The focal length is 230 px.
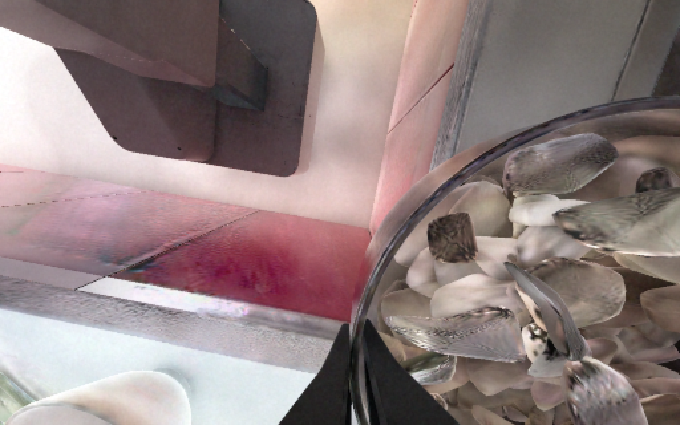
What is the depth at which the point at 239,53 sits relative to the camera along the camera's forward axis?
52.1cm

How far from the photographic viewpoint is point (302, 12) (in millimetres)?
643

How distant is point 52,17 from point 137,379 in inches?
13.59

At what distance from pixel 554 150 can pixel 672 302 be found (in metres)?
0.06

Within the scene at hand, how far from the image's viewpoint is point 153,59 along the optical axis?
0.997 ft

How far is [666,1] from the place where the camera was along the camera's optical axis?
147 mm

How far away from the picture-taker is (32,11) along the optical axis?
21.6 cm

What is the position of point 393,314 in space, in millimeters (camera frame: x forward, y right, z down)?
(108, 25, 48)

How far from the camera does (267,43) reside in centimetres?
66.4

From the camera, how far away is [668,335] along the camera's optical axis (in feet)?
0.36

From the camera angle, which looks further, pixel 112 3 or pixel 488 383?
pixel 112 3

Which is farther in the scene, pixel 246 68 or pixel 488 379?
pixel 246 68

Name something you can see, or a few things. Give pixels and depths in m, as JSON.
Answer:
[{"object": "mushroom slice", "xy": [638, 213], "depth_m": 0.052}]

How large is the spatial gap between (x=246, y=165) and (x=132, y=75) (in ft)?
1.04

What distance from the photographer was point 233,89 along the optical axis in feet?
1.73

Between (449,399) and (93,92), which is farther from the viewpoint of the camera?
(93,92)

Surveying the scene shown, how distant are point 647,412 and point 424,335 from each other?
0.06 metres

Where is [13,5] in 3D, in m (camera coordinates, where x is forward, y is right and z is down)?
(0.212, -0.300, -0.190)
